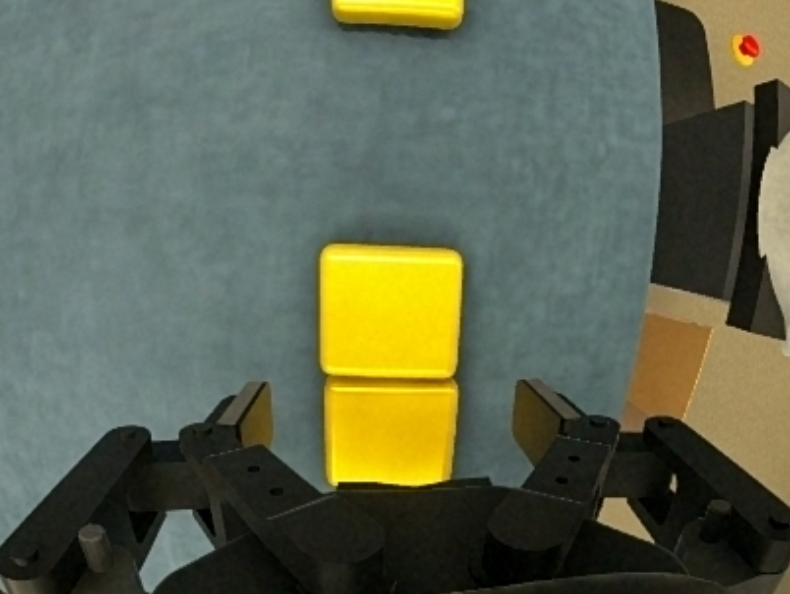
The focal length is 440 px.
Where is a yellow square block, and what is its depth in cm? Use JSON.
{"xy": [403, 327], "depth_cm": 20.6}
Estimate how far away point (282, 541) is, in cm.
5.3
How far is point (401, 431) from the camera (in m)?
0.21
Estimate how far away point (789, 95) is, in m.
0.19
